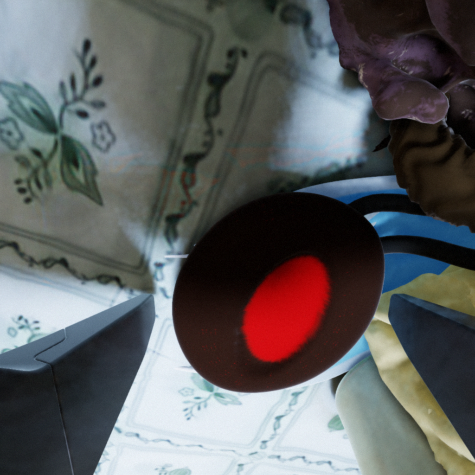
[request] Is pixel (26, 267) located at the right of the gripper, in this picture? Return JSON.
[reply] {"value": false}
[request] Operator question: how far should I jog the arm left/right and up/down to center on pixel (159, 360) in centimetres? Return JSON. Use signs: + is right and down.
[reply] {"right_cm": -4.9, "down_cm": 3.7}
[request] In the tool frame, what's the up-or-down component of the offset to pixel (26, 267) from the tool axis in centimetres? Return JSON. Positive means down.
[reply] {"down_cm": -1.2}
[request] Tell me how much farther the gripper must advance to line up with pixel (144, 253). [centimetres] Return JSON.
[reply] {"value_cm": 0.6}
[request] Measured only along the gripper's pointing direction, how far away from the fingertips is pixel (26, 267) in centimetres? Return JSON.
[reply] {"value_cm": 0.8}
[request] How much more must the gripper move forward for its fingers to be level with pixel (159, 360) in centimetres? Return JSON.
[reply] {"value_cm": 1.8}
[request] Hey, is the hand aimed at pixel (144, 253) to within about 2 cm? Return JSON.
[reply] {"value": false}
